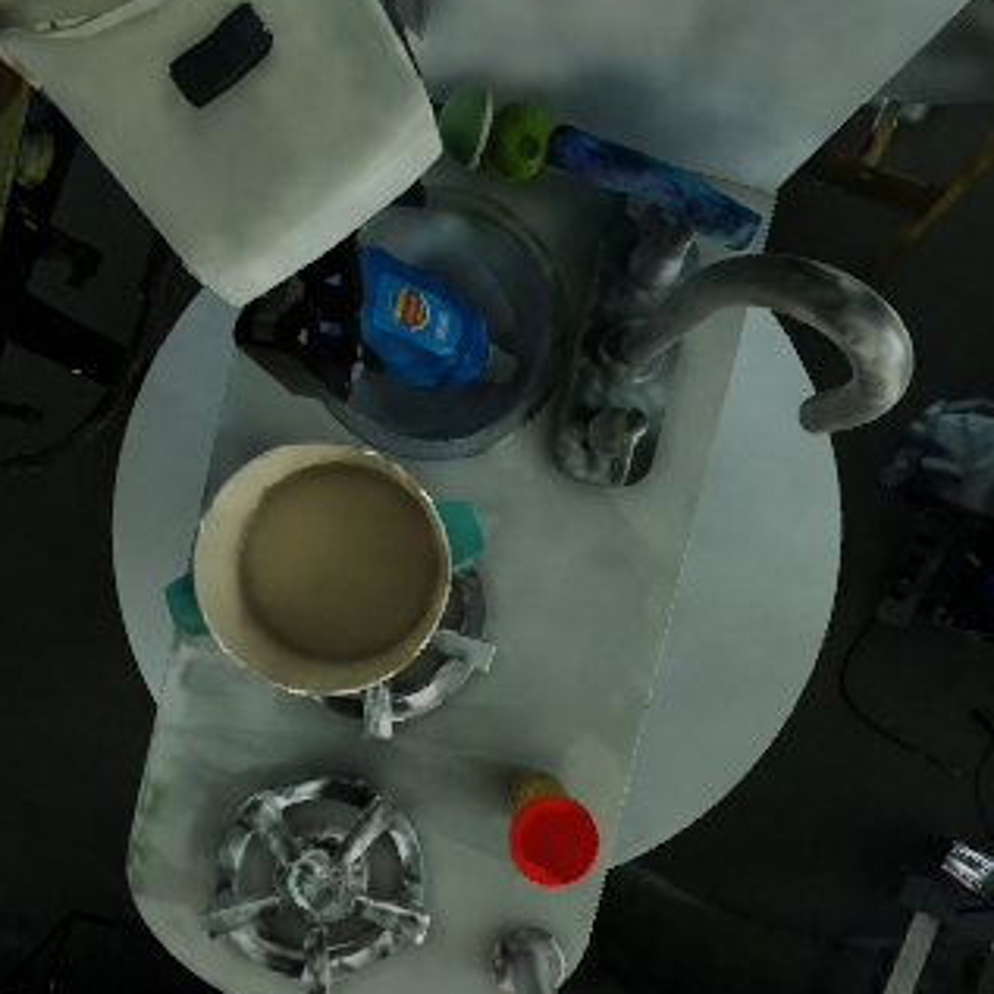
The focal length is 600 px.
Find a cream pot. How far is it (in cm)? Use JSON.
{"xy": [305, 559], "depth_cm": 34.8}
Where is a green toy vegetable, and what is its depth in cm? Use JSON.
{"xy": [509, 133], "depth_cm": 33.3}
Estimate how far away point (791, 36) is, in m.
0.269
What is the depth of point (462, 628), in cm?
37.9
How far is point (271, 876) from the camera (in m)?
0.386
